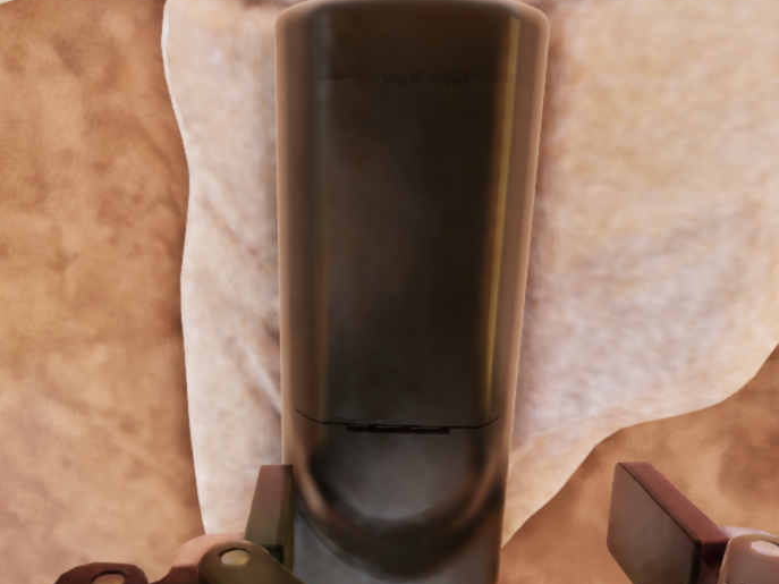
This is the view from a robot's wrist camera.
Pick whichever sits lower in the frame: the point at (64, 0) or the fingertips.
the fingertips
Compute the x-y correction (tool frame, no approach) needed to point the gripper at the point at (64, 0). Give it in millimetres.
84 millimeters to the left, 106 millimeters up
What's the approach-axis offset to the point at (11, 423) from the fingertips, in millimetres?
approx. 15 millimeters
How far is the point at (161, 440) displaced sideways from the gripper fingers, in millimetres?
68 millimeters to the left
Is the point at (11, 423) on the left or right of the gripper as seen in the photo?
left
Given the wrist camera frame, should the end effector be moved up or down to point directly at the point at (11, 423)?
up
